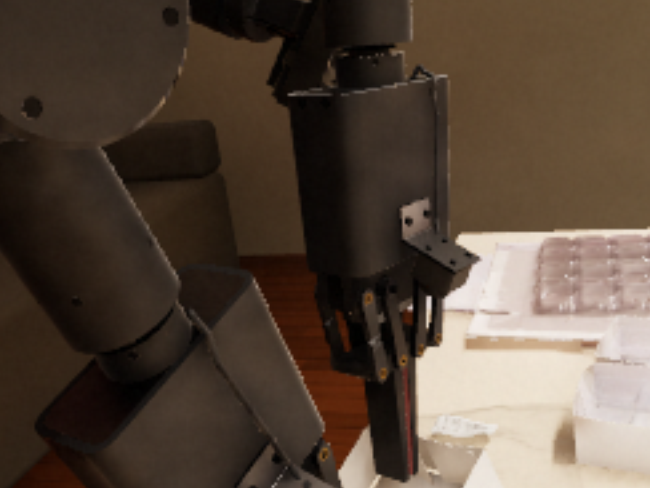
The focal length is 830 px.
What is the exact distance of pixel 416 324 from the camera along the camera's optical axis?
0.470m

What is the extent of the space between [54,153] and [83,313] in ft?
0.188

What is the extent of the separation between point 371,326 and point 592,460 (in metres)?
0.268

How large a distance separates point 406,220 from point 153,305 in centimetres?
17.9

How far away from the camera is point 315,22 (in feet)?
2.237

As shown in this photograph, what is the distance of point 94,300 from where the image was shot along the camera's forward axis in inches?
11.01

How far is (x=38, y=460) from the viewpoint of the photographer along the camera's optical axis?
2.124 meters

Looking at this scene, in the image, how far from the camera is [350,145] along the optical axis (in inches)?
15.82

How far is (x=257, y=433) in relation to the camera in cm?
34.5

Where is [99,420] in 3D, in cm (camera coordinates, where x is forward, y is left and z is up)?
(29.8, 8.1, -6.3)

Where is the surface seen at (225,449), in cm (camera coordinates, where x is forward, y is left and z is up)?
(33.1, 4.0, -8.2)

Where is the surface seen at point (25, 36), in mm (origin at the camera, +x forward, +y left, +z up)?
(173, 62, 43)

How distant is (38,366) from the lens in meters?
2.130

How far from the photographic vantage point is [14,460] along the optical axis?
6.676 ft

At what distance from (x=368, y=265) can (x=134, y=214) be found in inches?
6.34

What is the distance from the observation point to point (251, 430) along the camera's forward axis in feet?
1.123
